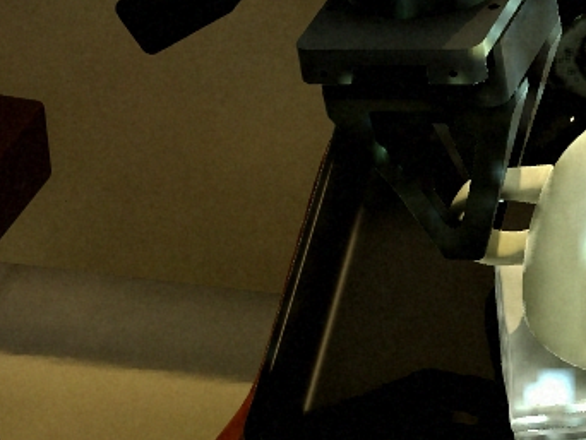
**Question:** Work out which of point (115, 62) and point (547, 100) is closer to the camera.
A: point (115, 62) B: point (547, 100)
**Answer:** B

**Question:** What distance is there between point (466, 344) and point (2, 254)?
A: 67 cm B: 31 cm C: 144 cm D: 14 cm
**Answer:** C

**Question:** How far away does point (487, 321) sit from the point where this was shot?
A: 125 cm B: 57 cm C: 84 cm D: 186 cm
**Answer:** A

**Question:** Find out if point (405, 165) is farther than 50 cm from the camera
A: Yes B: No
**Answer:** A

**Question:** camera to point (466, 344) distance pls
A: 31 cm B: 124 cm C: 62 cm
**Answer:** B

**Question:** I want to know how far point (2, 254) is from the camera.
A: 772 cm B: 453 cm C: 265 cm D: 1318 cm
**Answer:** C

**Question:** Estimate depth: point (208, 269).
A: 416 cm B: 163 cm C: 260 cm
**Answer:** C

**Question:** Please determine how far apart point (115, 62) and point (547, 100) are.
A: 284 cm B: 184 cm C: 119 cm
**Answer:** C

